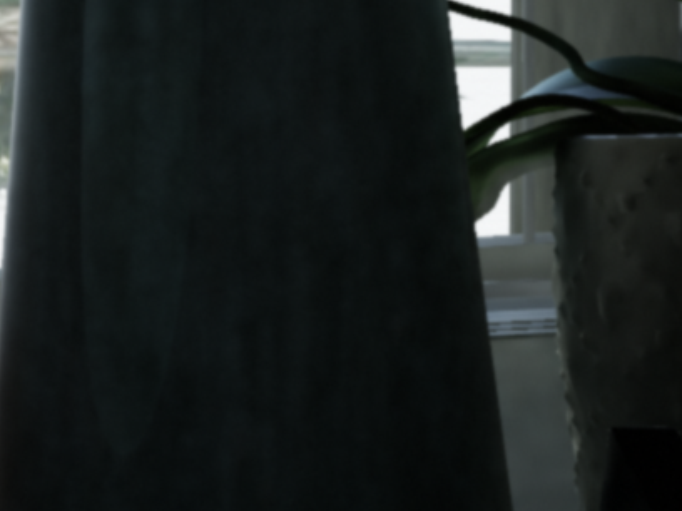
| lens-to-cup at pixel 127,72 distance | 4.4 in |
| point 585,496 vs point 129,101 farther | point 585,496 |
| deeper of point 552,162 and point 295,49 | point 552,162 |
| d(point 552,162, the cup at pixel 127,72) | 4.5 in |
